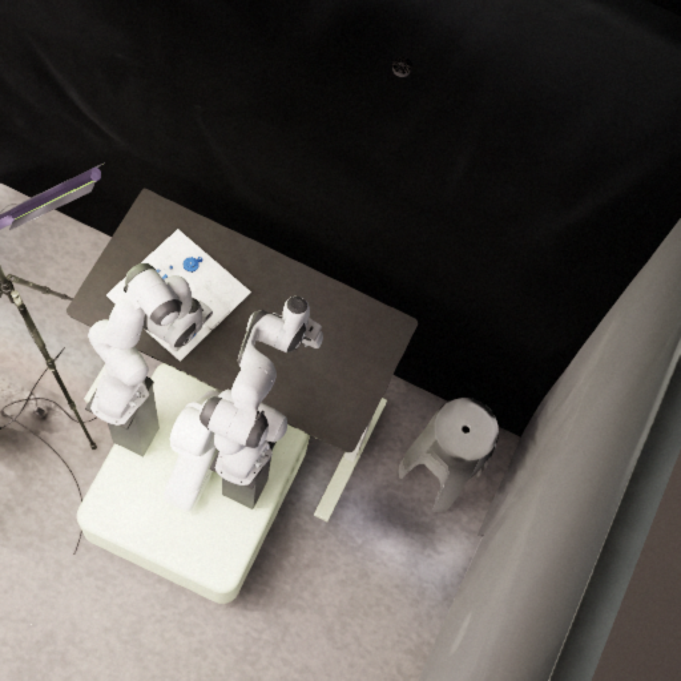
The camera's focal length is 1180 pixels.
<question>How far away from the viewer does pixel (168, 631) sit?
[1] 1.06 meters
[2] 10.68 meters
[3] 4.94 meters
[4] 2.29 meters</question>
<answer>[3]</answer>
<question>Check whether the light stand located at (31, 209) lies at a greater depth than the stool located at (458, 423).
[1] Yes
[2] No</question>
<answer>[2]</answer>
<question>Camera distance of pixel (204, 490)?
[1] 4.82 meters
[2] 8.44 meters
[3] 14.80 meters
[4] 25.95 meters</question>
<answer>[1]</answer>
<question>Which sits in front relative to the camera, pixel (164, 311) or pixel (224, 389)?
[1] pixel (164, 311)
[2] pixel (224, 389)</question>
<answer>[1]</answer>
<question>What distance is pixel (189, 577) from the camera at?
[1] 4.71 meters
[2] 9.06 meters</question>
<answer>[1]</answer>
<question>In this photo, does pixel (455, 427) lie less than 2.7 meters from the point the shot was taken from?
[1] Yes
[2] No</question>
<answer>[2]</answer>
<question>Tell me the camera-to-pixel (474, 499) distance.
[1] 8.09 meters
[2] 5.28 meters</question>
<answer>[2]</answer>
